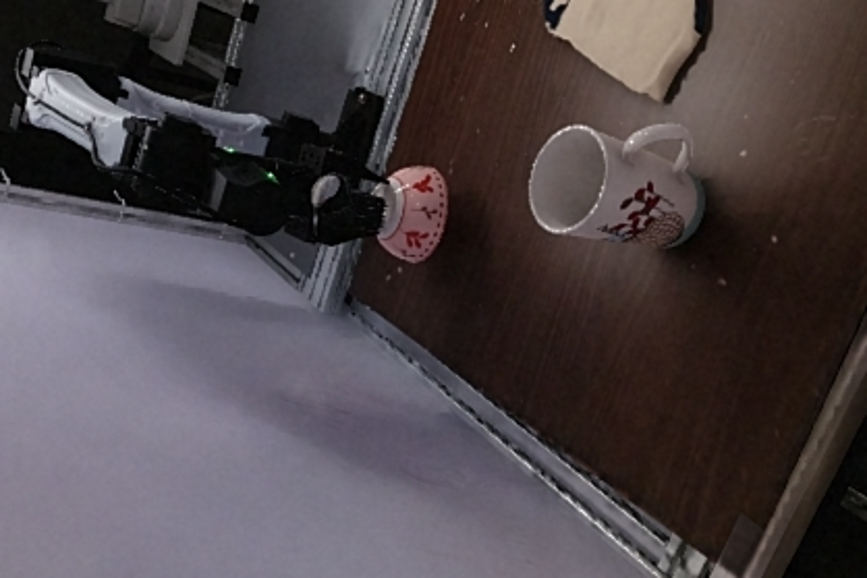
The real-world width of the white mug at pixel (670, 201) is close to 88 mm.
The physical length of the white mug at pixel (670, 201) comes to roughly 155 mm.
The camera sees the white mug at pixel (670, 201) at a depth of 818 mm.
